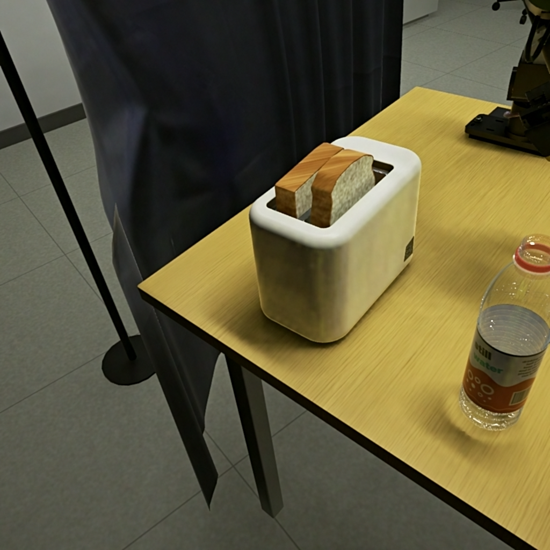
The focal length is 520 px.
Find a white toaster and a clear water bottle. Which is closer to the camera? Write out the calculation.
White toaster: pixel (336, 283), depth: about 56.5 cm
Clear water bottle: pixel (490, 391), depth: about 48.8 cm
Compare the depths: 48.8 < 56.5
Answer: clear water bottle
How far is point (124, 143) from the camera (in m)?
0.98
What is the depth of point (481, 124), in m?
0.97
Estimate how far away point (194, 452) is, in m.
1.14
